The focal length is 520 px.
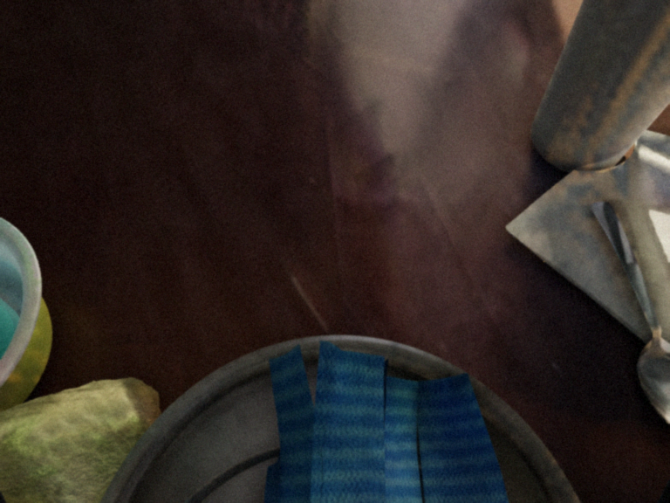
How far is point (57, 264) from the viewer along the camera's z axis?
0.34 m

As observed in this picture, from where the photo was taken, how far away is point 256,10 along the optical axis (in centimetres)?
46.5

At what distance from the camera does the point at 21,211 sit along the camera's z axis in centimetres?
35.9

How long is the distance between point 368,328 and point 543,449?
130mm

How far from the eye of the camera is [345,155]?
1.261ft

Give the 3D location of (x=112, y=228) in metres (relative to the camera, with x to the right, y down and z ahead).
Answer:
(-0.151, -0.016, 0.353)

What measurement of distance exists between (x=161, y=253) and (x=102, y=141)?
0.370ft

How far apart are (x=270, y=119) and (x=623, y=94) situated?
0.24 m

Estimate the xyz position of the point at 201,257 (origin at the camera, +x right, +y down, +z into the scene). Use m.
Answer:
(-0.089, 0.004, 0.342)

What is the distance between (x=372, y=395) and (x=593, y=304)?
0.22m

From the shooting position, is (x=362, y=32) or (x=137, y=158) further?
(x=362, y=32)

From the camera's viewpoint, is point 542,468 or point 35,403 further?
point 35,403

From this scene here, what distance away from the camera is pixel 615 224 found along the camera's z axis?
0.34m

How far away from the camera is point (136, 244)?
0.35 meters

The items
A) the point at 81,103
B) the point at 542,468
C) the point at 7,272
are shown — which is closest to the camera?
the point at 542,468

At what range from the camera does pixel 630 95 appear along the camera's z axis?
30.4cm

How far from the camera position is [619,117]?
0.32 meters
